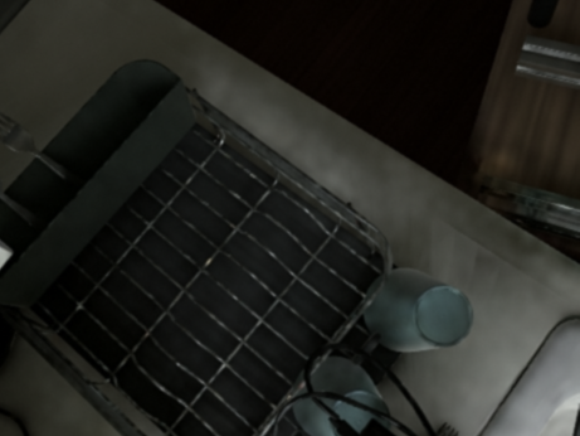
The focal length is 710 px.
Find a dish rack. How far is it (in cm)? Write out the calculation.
Pixel: (106, 407)
Endpoints: (107, 421), (319, 184)
Size in the image = sqrt((319 - 107)^2 + (421 - 184)^2) = 318 px
Actual size ≈ 34.1 cm
Distance from the camera = focal length * actual size / size in the image = 710 * 34.1 / 318 = 76.1 cm
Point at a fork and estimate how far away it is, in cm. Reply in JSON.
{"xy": [15, 137], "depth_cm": 74.4}
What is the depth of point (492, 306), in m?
0.784
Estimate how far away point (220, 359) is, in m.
0.766
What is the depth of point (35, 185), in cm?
78.7
